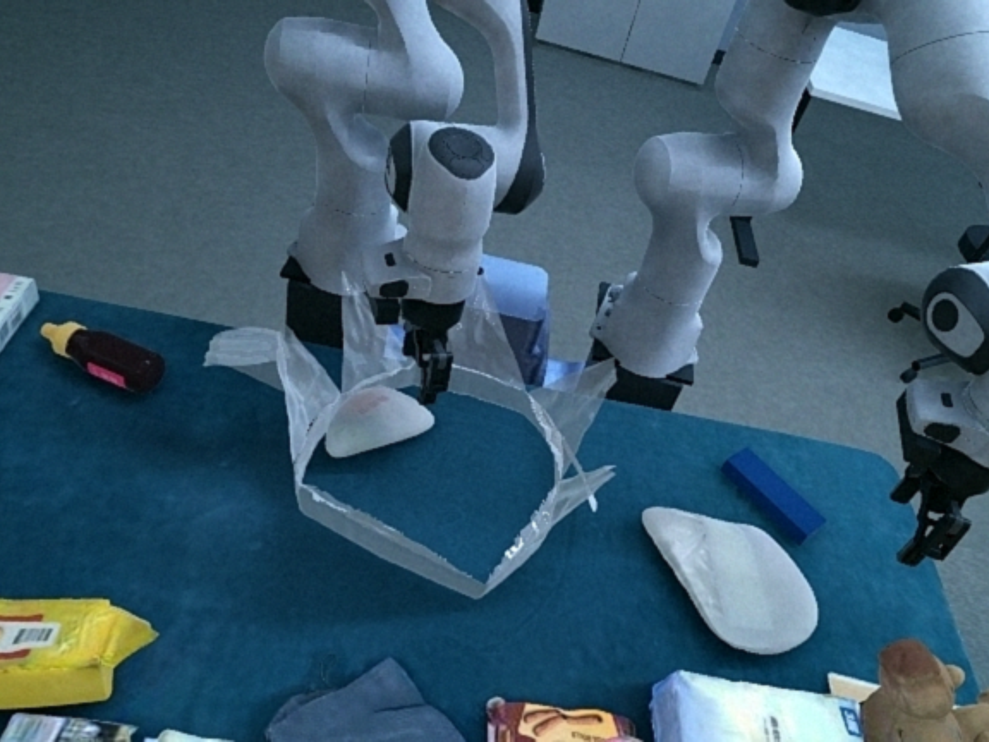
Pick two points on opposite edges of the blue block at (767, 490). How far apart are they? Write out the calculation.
Physical span ≈ 15.7 cm
Edges: (731, 456), (814, 534)
Span in the image = √((814 − 731)² + (534 − 456)²) = 114 px
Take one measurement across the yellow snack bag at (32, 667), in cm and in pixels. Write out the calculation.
Physical span ≈ 10.3 cm
Edges: (32, 599), (32, 707)
Span in the image = 707 − 599 = 108 px
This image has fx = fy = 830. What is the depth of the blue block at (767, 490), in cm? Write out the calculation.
Depth = focal length × physical span ÷ span in the image = 830 × 15.7 ÷ 114 = 114.3 cm
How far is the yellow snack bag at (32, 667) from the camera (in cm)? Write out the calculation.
Depth = focal length × physical span ÷ span in the image = 830 × 10.3 ÷ 108 = 79.2 cm
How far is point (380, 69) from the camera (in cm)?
105.9
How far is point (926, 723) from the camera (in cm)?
87.2
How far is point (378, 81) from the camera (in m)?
1.065
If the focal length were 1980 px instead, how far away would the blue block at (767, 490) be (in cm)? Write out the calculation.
Depth = focal length × physical span ÷ span in the image = 1980 × 15.7 ÷ 114 = 272.7 cm
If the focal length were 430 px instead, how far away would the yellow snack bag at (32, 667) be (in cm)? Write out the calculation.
Depth = focal length × physical span ÷ span in the image = 430 × 10.3 ÷ 108 = 41.0 cm
